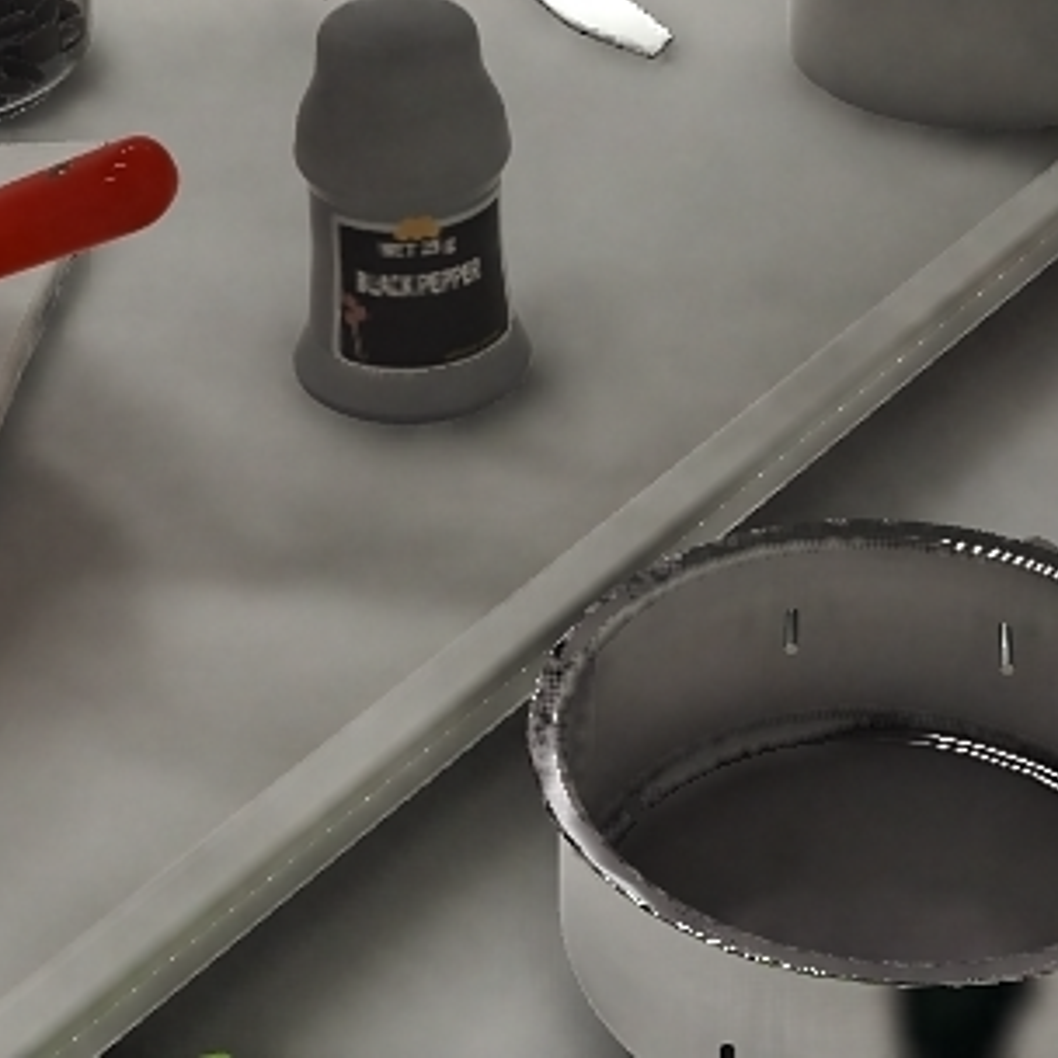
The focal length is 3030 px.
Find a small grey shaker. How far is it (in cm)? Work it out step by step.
Pixel: (395, 227)
Endpoints: (309, 207), (501, 207)
Apparent span = 501 - 309 = 192 px
Real span ≈ 3.4 cm
Distance = focal length × real span / apparent span = 3030 × 3.4 / 192 = 53.7 cm
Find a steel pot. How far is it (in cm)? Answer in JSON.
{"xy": [910, 847], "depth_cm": 44.7}
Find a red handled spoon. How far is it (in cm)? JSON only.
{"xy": [43, 227], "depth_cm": 44.3}
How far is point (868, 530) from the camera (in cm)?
45.6
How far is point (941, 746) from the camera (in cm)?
46.7
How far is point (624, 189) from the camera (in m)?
0.619
